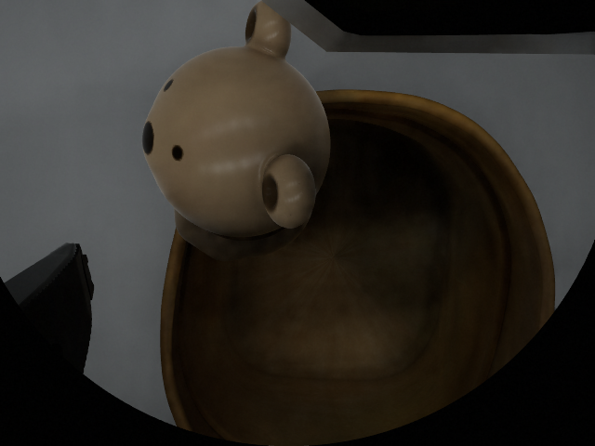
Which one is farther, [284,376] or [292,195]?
[284,376]

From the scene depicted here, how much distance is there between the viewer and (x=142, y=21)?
18.4cm

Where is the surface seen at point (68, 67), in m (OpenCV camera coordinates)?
(-0.065, -0.044, 0.185)

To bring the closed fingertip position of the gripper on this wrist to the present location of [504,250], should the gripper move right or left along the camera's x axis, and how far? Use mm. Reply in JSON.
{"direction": "right", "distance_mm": 32}

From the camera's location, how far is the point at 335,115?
0.126 metres

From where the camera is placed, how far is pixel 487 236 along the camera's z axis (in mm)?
137

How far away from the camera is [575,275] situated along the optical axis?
0.189 meters

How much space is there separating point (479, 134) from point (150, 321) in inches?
4.58

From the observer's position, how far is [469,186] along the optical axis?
0.448 feet

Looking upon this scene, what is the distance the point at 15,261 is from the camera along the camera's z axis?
18.8 cm

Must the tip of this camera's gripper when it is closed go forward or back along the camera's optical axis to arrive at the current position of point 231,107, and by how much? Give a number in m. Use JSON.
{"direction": "back", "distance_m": 0.038}

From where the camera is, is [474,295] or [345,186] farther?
[345,186]

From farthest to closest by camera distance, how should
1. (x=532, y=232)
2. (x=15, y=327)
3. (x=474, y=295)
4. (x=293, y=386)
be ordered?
(x=293, y=386), (x=474, y=295), (x=532, y=232), (x=15, y=327)

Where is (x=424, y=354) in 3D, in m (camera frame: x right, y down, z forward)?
(0.034, 0.035, 0.173)

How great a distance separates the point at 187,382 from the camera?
0.404ft

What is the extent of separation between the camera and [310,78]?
0.185 meters

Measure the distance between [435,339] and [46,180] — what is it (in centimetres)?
11.7

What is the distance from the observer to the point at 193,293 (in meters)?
0.142

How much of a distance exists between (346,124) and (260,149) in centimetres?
9.3

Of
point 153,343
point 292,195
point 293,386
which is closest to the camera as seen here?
point 292,195

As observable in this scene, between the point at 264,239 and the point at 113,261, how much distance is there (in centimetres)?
9.7

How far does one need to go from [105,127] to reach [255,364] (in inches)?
3.10

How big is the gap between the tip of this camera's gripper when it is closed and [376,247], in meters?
0.057

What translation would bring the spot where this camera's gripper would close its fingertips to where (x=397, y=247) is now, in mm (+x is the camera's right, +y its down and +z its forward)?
(19, -1, 56)

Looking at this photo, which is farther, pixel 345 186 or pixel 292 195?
pixel 345 186

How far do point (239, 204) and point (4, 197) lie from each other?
0.414ft

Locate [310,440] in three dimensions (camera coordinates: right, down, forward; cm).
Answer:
(0.3, 4.6, 13.7)
